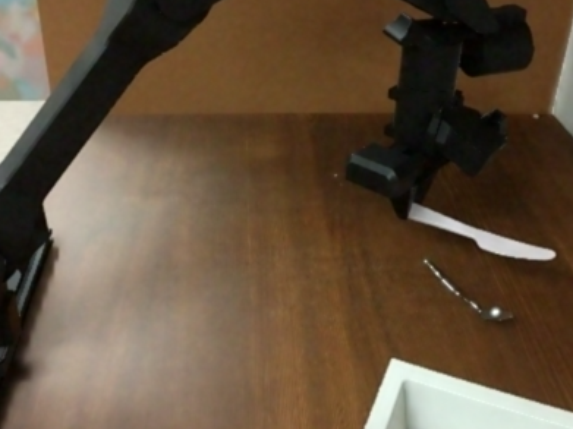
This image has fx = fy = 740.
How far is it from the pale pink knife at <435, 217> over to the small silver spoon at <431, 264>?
The distance of the pale pink knife at <435, 217> from the small silver spoon at <431, 264> is about 8.7 cm.
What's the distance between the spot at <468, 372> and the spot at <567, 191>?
From the spot at <468, 372> to the spot at <567, 191> it is 40.5 cm.
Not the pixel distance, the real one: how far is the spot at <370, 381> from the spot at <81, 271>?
The actual distance between the spot at <370, 381> and the spot at <81, 271> is close to 34.2 cm.
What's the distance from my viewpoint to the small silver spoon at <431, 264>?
Looking through the camera, the small silver spoon at <431, 264> is about 84.9 cm away.
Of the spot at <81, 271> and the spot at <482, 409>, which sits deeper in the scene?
As for the spot at <81, 271> and the spot at <482, 409>, the farther away is the spot at <81, 271>.
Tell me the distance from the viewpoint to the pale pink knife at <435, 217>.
Looking through the camera, the pale pink knife at <435, 217> is about 78.2 cm away.
